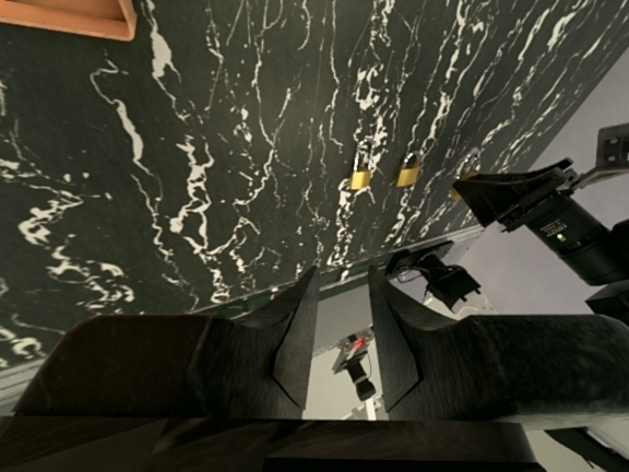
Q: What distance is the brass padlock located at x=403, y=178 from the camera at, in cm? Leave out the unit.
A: 37.1
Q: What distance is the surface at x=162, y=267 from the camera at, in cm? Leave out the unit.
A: 32.8
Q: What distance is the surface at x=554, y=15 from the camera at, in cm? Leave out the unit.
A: 28.3
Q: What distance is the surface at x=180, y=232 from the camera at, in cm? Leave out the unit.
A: 30.2
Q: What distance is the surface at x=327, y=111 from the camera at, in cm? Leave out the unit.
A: 26.4
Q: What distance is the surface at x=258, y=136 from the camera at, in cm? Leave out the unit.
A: 25.5
